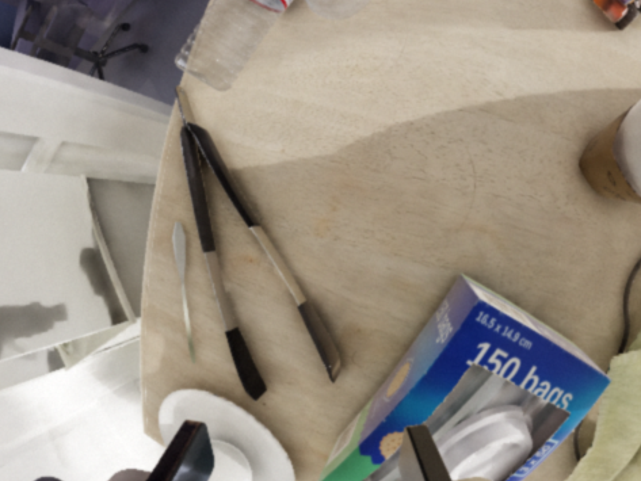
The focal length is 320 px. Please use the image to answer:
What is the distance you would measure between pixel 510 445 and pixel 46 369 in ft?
2.75

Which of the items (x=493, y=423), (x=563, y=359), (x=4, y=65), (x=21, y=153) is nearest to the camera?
(x=563, y=359)

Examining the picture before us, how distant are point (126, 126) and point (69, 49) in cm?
128.1

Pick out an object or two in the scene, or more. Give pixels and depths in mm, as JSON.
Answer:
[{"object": "green cloth", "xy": [632, 401], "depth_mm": 148}, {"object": "clear plastic bottle", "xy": [226, 38], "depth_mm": 224}, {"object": "black cord", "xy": [638, 263], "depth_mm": 179}, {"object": "office chair", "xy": [69, 30], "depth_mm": 1012}]

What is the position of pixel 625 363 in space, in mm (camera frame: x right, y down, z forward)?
(233, 101, 153)

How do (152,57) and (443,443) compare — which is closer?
(443,443)

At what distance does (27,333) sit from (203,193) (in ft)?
1.03

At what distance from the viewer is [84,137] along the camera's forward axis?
44.3 cm

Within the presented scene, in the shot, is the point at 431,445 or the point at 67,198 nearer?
the point at 431,445

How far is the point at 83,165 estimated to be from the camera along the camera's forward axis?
521mm

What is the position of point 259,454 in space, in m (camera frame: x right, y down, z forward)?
(-0.067, 0.240, 0.298)

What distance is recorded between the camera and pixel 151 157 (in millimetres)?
661

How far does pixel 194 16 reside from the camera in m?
1.35

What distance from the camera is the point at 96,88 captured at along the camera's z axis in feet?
1.26

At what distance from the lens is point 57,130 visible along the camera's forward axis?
1.253 feet

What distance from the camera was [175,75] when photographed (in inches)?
54.89

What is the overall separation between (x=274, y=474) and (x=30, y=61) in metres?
0.61

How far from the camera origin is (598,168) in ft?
0.54
